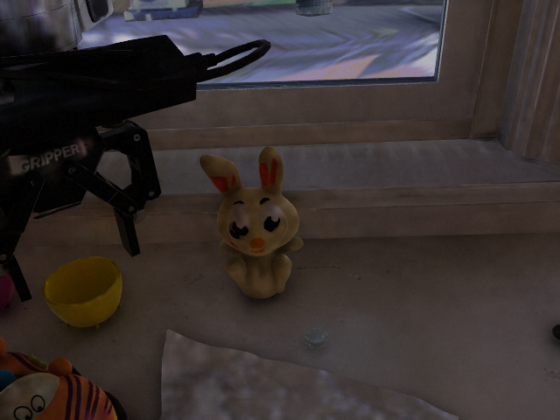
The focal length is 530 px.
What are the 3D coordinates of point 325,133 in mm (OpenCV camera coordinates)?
(43, -72, 499)

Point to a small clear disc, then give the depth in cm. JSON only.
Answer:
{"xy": [317, 341], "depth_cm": 38.4}

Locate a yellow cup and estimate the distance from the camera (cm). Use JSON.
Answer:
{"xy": [85, 284], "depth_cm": 44.4}

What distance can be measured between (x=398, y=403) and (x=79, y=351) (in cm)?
23.6

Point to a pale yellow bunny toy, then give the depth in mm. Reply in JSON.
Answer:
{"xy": [251, 234], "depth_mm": 380}

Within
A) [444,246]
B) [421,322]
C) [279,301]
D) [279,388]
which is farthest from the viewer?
[444,246]

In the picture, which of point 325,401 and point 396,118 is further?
point 396,118

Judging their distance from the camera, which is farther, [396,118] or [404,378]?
[396,118]

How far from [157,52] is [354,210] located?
251 millimetres

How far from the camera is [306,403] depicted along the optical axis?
1.126 feet

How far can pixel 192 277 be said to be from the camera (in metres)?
0.46

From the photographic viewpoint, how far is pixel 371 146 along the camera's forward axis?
0.49m

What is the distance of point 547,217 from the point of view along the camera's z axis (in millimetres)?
480

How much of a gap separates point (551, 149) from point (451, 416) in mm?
246

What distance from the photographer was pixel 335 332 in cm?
40.1

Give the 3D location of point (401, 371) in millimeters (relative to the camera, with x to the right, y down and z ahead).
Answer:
(84, 112, 368)

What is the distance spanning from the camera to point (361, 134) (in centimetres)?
49.9

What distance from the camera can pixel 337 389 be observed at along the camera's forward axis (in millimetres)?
356

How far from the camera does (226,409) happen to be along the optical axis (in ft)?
1.12

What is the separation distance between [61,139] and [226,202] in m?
0.12
